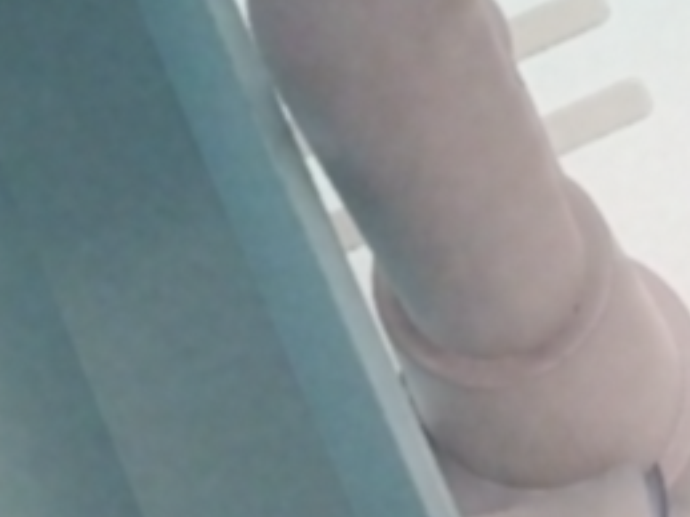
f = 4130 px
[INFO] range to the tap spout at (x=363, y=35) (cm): 46
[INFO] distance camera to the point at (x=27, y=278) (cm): 61
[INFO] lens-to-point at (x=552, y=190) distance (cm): 54
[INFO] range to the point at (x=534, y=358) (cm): 57
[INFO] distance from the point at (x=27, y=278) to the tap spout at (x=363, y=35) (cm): 16
